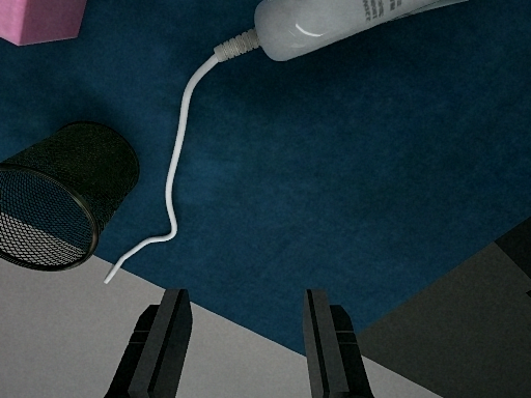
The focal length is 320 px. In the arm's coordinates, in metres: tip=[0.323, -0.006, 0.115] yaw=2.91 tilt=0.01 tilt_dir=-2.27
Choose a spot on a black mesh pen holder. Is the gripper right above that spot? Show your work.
Black mesh pen holder: pixel (110, 161)
Spot straight below the gripper: (256, 132)
Error right in the image ≈ -0.116 m
Error up in the image ≈ -0.010 m
Image right, in the arm's axes = (cos(yaw), sin(yaw)) = (cos(2.91), sin(2.91)) = (-0.973, 0.230)
Image up, in the arm's axes = (-sin(yaw), cos(yaw)) = (-0.230, -0.973)
Move = error right × image right + error up × image up = -0.116 × (-0.973, 0.230) + (-0.010) × (-0.230, -0.973) = (0.115, -0.017) m
Target = tip + move = (0.323, -0.006) + (0.115, -0.017) = (0.438, -0.023) m
Distance to move = √(0.115² + (-0.017)²) = 0.116 m
Lined up (within 0.02 m)? 0.116 ≥ 0.02, so no
